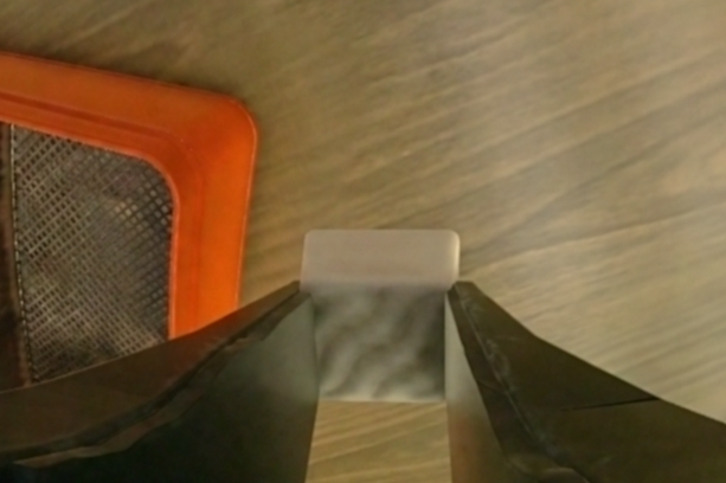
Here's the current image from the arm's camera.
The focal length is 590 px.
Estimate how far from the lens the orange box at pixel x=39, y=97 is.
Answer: 14.5 cm from the camera.
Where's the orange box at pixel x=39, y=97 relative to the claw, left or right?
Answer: Left, that's it.
